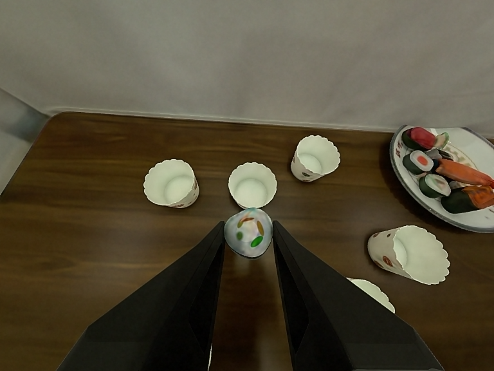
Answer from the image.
Measured from the camera, the farther of the red tuna sushi at pixel (x=426, y=142) and the white paper cup at pixel (x=419, y=259) is the red tuna sushi.
In this image, the depth of the sushi boat is roughly 19.8 centimetres.
In reality, the sushi roll at pixel (x=253, y=233) is 3.7 centimetres wide.
